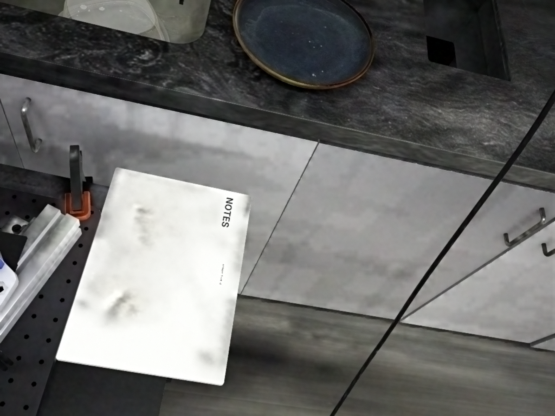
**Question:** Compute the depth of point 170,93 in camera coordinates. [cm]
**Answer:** 70.6 centimetres

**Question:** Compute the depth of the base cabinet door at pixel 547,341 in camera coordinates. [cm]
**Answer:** 145.5 centimetres

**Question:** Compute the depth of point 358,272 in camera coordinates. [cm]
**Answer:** 119.1 centimetres

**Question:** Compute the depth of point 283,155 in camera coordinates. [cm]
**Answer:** 82.0 centimetres

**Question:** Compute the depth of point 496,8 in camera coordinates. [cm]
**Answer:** 97.6 centimetres

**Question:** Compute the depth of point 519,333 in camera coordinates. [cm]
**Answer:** 145.2 centimetres

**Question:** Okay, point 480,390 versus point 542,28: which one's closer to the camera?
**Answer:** point 542,28

